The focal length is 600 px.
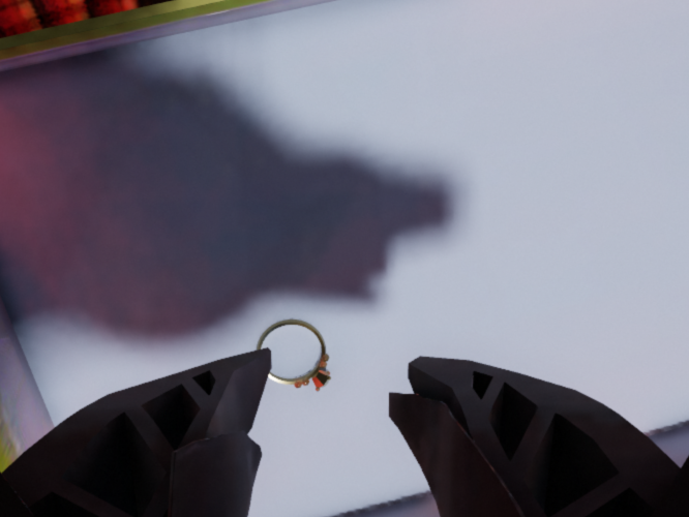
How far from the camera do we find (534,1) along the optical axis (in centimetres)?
15.4

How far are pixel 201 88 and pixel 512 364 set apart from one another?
0.387ft

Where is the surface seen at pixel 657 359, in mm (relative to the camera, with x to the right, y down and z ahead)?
(99, 32, 187)

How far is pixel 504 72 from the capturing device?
0.158 m

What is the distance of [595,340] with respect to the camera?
18.3 cm

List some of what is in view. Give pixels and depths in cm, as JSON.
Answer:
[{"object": "ring", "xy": [315, 374], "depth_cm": 17.3}]

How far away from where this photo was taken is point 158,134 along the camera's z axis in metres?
0.153

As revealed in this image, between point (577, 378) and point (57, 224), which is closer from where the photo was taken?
point (57, 224)

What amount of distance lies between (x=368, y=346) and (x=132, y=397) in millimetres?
91

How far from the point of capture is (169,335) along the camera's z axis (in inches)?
6.58

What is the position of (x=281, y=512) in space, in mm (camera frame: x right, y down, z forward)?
(-19, 79, 187)

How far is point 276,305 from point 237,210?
29 mm

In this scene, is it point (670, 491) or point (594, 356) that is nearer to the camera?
point (670, 491)

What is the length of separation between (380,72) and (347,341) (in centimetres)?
7.4

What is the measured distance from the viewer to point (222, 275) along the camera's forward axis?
0.164 m

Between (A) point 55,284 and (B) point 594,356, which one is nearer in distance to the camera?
(A) point 55,284

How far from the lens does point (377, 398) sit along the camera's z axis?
0.180 metres

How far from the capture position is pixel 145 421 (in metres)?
0.083
